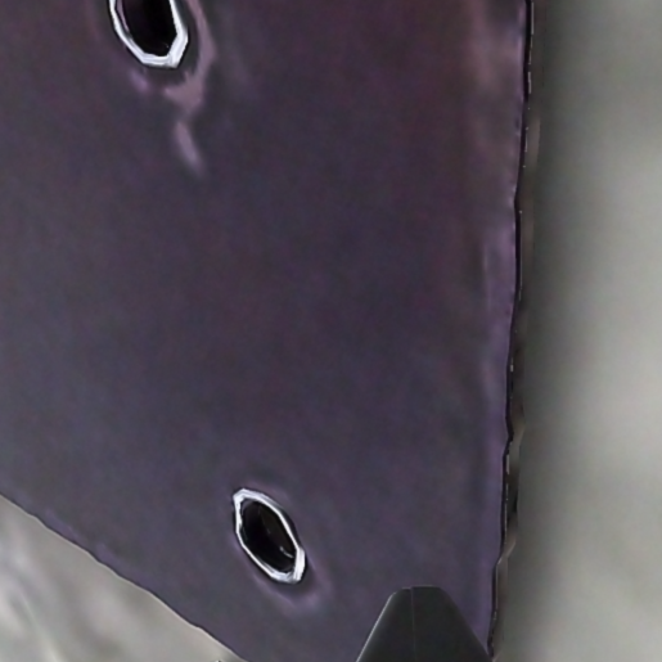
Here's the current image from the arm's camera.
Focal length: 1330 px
### quick q: pixel <393, 189> farther from cam than pixel <426, 615>?
Yes.

### quick q: pixel <426, 608> farther from cam than pixel <133, 329>?
No.

### quick q: pixel <608, 286> farther from cam than pixel <589, 654>?
No.

### Need depth of pixel <239, 286> from the camera.
Its depth is about 172 millimeters.

